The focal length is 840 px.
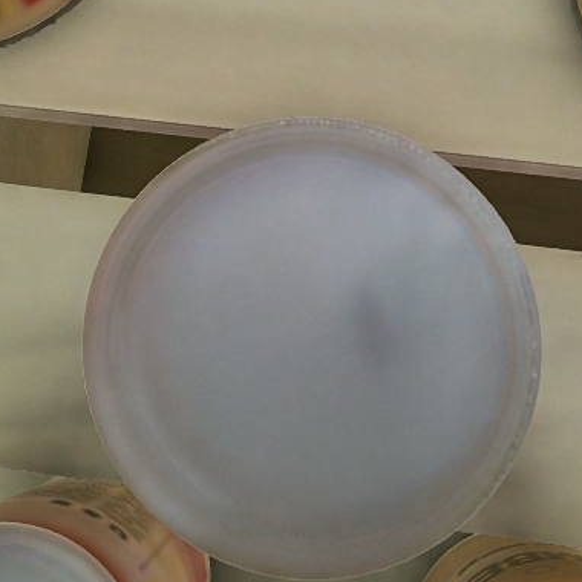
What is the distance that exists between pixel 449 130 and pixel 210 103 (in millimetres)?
42

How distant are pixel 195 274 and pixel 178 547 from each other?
12.9 cm

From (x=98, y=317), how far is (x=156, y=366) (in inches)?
0.40

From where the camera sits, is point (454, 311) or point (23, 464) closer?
point (454, 311)

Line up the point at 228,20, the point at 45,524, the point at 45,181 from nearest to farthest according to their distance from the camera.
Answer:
the point at 228,20 → the point at 45,524 → the point at 45,181

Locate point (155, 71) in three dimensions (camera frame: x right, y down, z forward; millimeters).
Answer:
(-24, -39, 147)

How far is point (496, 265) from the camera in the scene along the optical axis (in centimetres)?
11.1

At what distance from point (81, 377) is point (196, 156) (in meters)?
0.106

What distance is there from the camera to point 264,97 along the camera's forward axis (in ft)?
0.480

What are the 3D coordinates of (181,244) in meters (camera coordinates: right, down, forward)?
(-0.015, -0.006, 0.114)

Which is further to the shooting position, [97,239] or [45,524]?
[97,239]

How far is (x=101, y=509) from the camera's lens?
19.7 centimetres

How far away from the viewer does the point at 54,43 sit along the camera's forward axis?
0.148 metres

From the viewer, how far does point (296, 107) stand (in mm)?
146

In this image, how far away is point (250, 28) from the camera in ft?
0.484

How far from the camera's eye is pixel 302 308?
0.369 ft

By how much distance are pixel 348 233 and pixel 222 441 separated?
32 millimetres

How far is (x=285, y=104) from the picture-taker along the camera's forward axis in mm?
146

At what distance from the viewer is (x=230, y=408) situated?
111 mm

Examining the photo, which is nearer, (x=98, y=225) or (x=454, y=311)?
(x=454, y=311)

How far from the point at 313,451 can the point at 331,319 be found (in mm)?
17

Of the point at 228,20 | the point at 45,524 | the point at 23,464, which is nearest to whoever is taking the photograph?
the point at 228,20

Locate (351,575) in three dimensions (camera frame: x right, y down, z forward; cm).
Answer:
(0.7, 3.5, 10.7)
